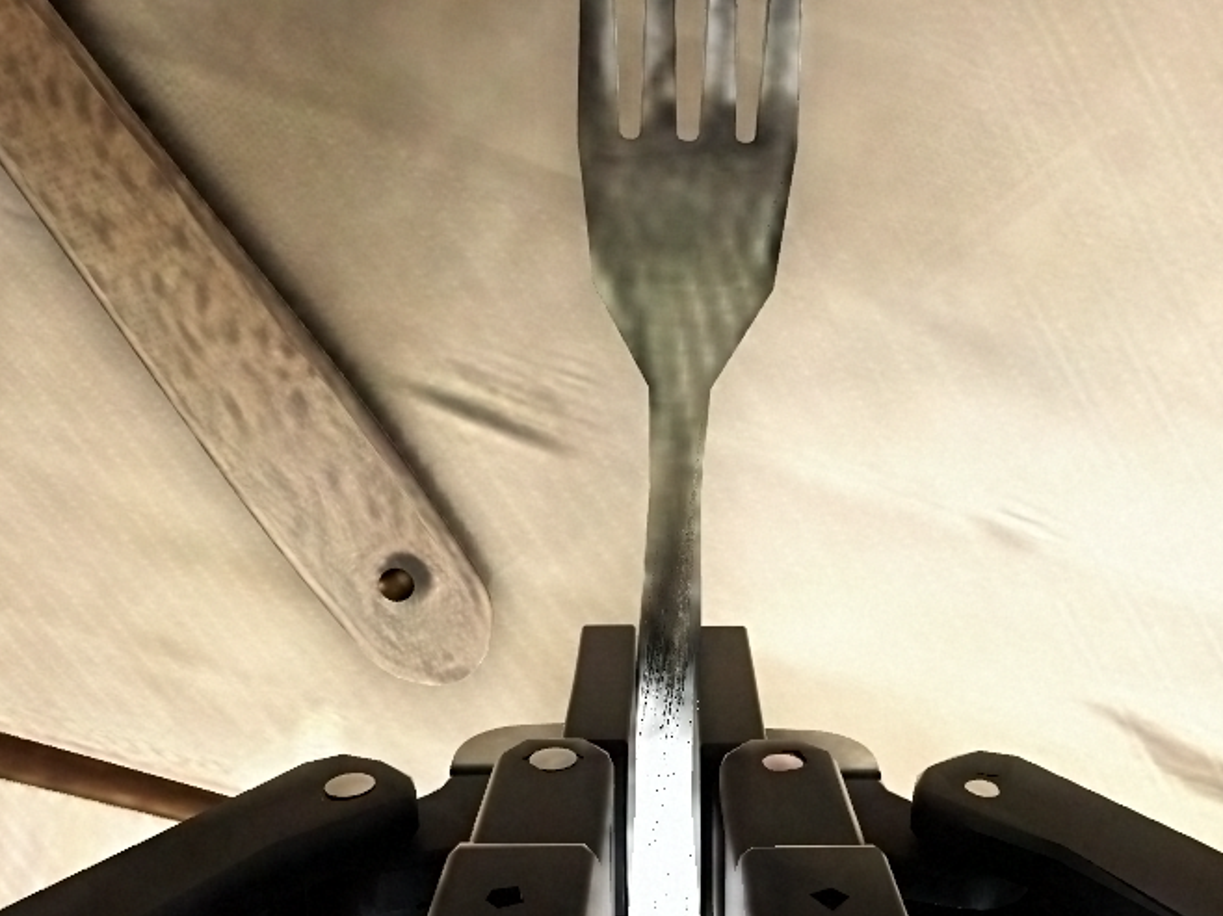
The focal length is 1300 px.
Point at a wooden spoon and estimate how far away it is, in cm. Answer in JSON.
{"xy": [93, 166], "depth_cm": 20.2}
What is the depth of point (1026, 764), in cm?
12.5
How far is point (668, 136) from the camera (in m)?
0.156
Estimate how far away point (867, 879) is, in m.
0.099
